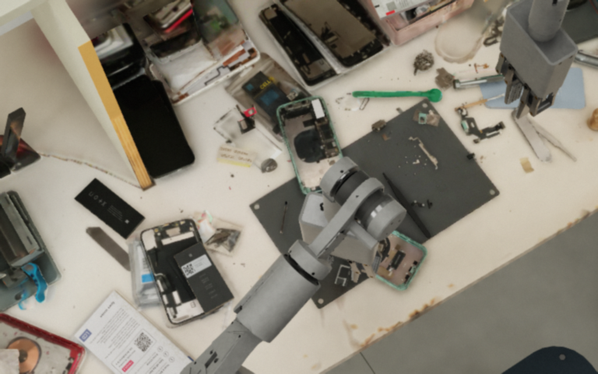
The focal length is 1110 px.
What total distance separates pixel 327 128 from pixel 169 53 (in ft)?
0.895

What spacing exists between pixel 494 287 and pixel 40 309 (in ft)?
3.523

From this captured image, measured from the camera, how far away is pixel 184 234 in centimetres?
159.5

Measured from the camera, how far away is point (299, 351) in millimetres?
1534

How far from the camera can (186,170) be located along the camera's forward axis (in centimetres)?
164.6

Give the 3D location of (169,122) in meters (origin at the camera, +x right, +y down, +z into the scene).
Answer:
(-0.194, -0.096, 1.656)

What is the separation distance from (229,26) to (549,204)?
560 mm

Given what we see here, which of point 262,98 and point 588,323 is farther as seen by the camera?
point 588,323

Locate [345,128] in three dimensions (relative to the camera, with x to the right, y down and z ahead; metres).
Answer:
(0.070, -0.088, 1.661)

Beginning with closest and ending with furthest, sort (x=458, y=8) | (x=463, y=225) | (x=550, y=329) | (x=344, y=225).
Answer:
1. (x=344, y=225)
2. (x=463, y=225)
3. (x=458, y=8)
4. (x=550, y=329)

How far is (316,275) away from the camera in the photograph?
121.0cm

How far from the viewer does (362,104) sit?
5.496 ft

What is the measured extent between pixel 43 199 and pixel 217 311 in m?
0.317

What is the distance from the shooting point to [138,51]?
1682 mm

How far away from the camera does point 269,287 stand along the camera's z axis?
1.210 meters

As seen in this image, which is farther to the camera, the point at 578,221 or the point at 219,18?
the point at 219,18

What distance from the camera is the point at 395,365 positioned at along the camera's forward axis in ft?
7.413
